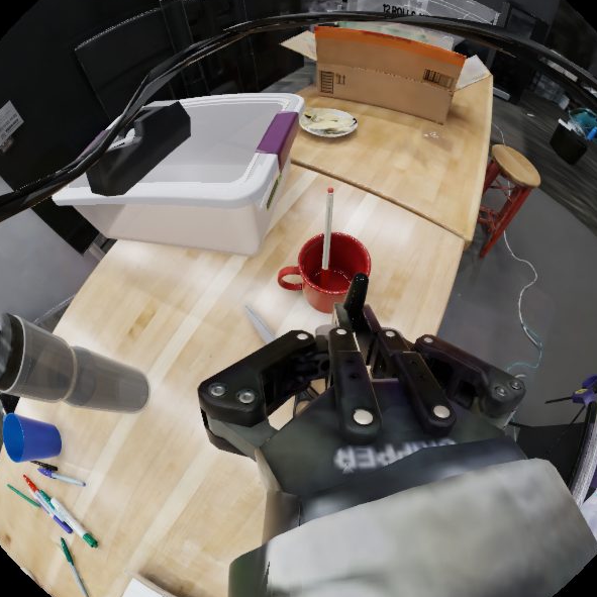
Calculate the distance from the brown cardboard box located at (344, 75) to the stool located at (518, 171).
1068mm.

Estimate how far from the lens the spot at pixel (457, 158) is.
524mm.

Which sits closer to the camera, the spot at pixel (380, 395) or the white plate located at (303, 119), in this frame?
The spot at pixel (380, 395).

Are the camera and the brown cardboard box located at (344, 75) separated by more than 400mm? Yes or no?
Yes.

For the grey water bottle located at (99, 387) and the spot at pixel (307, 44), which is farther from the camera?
The spot at pixel (307, 44).

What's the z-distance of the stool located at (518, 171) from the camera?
948mm.

